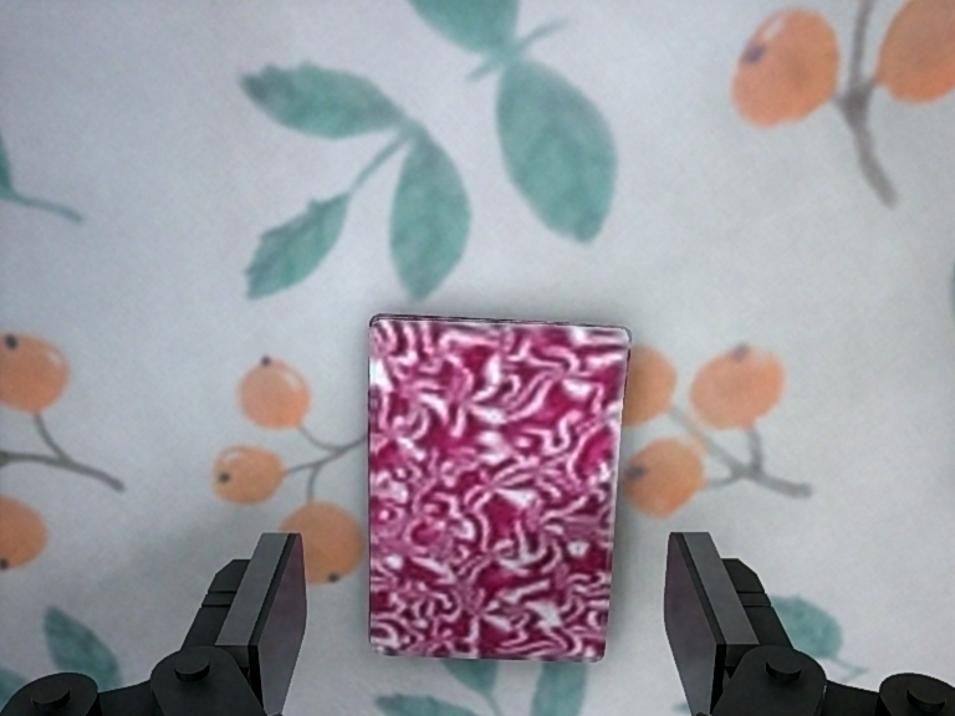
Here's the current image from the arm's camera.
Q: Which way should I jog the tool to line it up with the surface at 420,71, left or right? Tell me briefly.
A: Confirmed: left.
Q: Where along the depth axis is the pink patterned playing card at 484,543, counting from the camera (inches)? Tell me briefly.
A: Looks like 9.0 inches.
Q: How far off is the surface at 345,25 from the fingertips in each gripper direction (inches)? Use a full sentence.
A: You'd move 1.1 inches to the left, 3.9 inches up and 1.6 inches forward.
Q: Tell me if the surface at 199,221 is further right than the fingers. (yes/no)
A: No
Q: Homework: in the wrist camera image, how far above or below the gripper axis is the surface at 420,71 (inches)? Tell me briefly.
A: Nudge it 3.6 inches up.
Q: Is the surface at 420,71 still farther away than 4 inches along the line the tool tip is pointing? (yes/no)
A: No
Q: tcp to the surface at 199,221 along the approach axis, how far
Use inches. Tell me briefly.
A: 1.7 inches forward.
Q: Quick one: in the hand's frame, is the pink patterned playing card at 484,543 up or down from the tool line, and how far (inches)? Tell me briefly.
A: Go 0.6 inches down.
